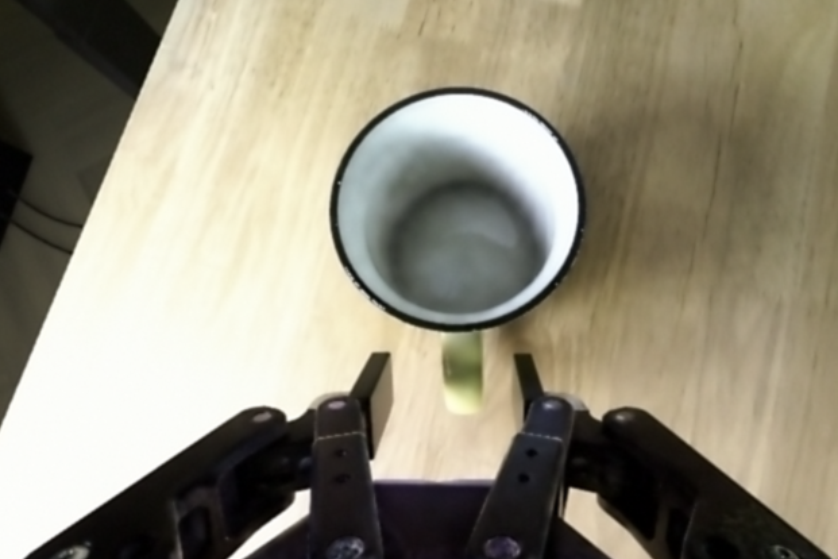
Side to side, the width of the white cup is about 9.3 centimeters.
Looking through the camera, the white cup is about 25.7 centimeters away.
